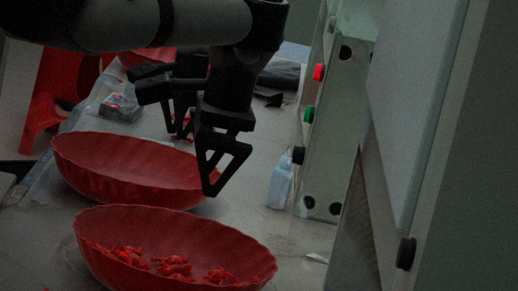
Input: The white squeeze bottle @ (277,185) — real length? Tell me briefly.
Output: It's 0.06 m long.
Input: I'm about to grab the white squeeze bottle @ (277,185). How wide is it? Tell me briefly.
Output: Approximately 0.03 m.
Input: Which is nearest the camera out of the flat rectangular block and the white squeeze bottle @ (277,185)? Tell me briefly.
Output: The white squeeze bottle is closer to the camera.
